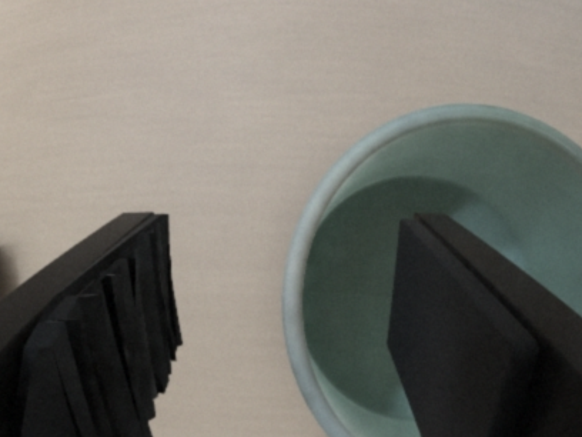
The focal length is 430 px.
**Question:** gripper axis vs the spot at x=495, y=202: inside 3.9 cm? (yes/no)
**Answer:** no

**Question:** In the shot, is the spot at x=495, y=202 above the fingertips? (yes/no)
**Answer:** Yes.

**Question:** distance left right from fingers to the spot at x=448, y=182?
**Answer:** Around 6.3 cm right.

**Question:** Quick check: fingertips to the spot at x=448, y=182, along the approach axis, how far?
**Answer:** Looks like 8.4 cm.

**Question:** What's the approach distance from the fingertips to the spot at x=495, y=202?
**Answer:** About 7.3 cm.

